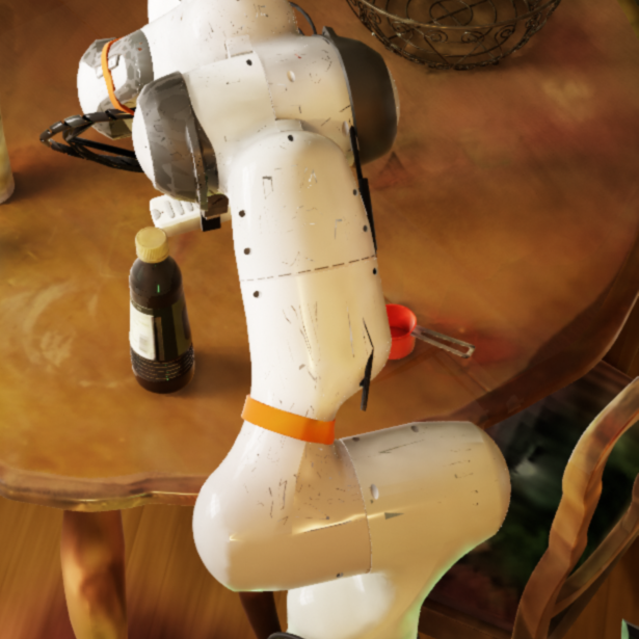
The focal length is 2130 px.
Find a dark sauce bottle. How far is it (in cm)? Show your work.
Pixel: (156, 333)
Endpoints: (129, 328), (188, 322)
Apparent size = √((188 - 129)² + (328 - 322)²) = 59 px
True size ≈ 6.2 cm
Distance = focal length × true size / apparent size = 2130 × 6.2 / 59 = 223.8 cm
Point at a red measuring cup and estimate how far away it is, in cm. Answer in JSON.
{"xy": [404, 340], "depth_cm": 228.9}
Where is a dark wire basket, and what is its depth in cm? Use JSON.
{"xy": [486, 62], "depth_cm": 259.3}
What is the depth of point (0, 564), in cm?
309.1
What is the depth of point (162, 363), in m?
2.247
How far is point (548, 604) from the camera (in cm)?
233.8
